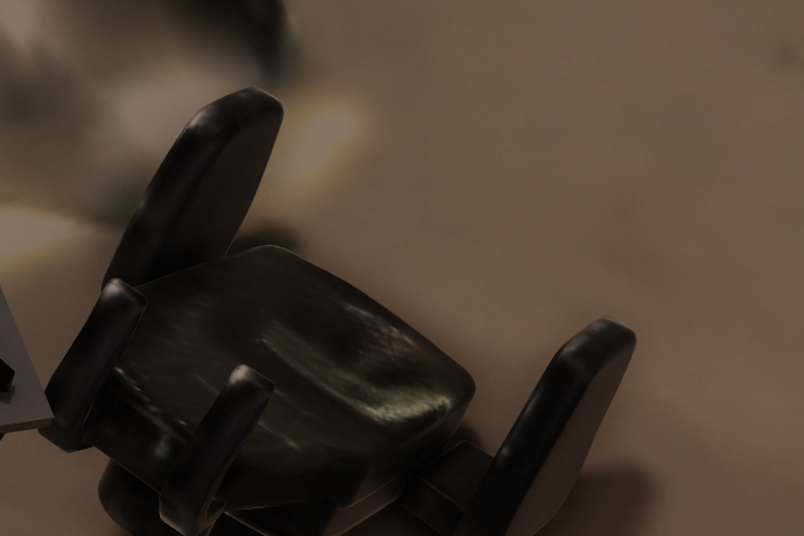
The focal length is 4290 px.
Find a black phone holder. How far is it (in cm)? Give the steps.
Pixel: (196, 354)
Edges: (112, 257), (535, 532)
Apparent size = sqrt((535 - 112)^2 + (532 - 257)^2) = 505 px
Actual size: about 7.8 cm
Distance = focal length * actual size / apparent size = 4290 * 7.8 / 505 = 66.3 cm
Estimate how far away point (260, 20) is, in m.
0.706
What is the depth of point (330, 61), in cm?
70.3
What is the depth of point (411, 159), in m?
0.696
